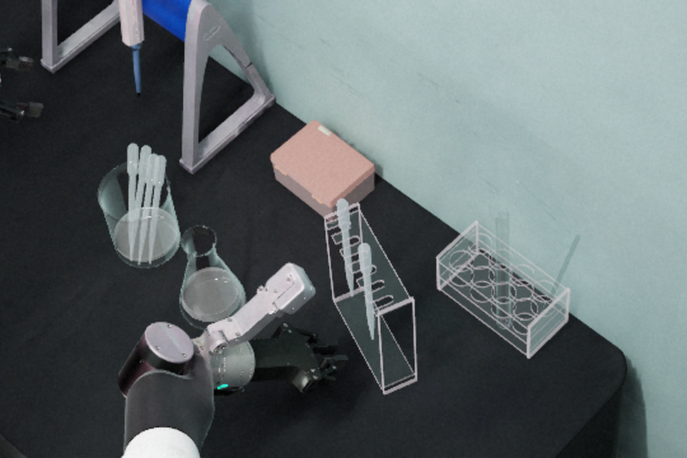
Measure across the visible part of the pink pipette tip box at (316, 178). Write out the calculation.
Physical size ~ 9.8 cm
Edge pixels: (300, 199), (345, 142)
Size in the image = sqrt((345 - 300)**2 + (199 - 142)**2) = 73 px
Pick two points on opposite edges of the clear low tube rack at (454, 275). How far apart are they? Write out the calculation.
Physical size ~ 17.4 cm
Edge pixels: (448, 245), (558, 330)
Size in the image = sqrt((558 - 448)**2 + (330 - 245)**2) = 139 px
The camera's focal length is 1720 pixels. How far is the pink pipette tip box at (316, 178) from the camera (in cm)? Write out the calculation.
Distance = focal length * physical size / size in the image = 1720 * 9.8 / 73 = 230.9 cm
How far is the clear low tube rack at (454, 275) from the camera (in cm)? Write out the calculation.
Distance = focal length * physical size / size in the image = 1720 * 17.4 / 139 = 215.3 cm
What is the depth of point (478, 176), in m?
2.113
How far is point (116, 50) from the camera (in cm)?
247.7
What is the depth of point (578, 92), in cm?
181.9
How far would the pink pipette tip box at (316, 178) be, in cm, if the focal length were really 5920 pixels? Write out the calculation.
Distance = focal length * physical size / size in the image = 5920 * 9.8 / 73 = 794.7 cm
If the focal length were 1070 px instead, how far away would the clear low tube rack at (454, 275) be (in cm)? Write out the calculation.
Distance = focal length * physical size / size in the image = 1070 * 17.4 / 139 = 133.9 cm
